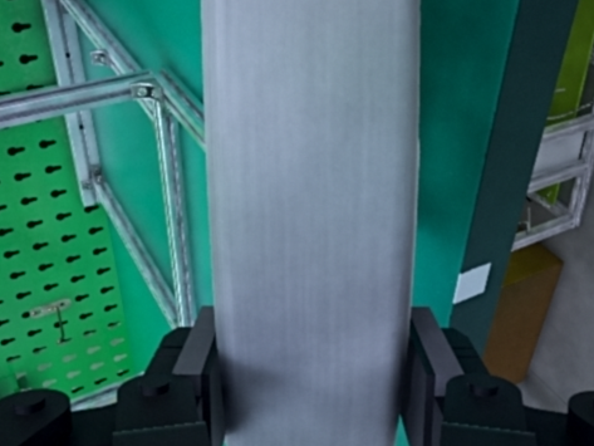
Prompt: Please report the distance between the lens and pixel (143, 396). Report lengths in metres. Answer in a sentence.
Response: Pixel (143, 396) sits about 0.112 meters away.

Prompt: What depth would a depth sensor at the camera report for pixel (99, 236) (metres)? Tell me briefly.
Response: Maybe 1.330 meters.

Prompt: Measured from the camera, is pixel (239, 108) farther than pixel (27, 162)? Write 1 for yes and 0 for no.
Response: 0

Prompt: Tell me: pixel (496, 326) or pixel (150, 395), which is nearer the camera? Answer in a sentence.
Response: The nearer one is pixel (150, 395).

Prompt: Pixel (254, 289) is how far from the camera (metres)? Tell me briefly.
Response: 0.122 meters, roughly.

